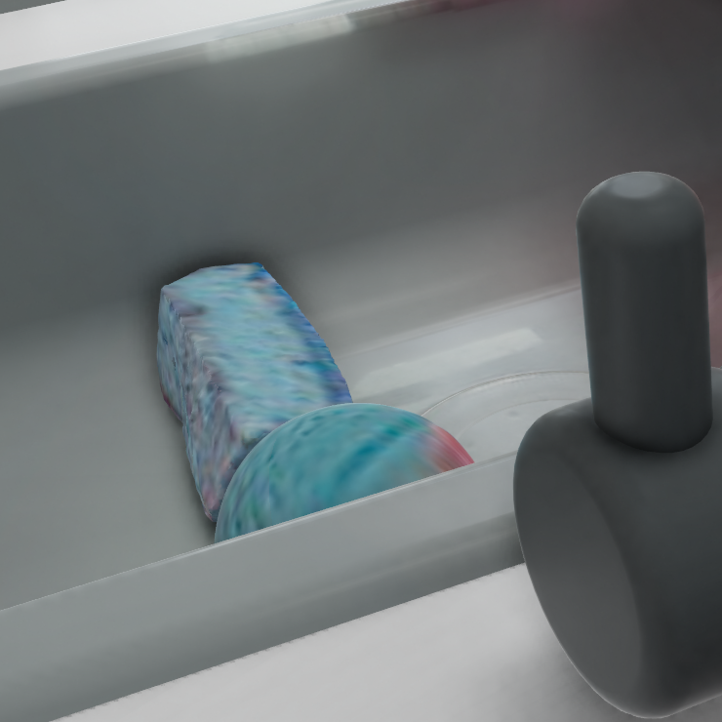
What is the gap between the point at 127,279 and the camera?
0.989 feet

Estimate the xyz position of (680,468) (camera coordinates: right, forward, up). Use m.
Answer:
(0.023, 0.108, -0.008)

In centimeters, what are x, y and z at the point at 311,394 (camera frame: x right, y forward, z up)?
(-0.9, 25.7, -0.6)

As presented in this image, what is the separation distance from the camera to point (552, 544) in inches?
4.71

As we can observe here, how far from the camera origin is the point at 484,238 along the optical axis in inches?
12.79

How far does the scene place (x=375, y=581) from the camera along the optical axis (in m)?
0.15

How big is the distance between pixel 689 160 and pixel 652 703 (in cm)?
24.3

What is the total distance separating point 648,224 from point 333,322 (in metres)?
0.21

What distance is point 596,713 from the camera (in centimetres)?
13.2

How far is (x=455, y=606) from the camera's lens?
0.15m

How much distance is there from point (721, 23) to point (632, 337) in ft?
0.80

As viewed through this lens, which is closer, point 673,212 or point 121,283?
point 673,212

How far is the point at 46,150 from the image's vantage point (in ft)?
0.94

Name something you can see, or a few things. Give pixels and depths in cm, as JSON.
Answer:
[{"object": "dark grey faucet", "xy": [696, 551], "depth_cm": 10.6}]

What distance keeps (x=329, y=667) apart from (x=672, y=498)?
4.7 cm

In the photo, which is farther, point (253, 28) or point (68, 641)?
point (253, 28)

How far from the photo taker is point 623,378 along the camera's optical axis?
0.11m

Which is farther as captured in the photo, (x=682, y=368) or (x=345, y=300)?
(x=345, y=300)
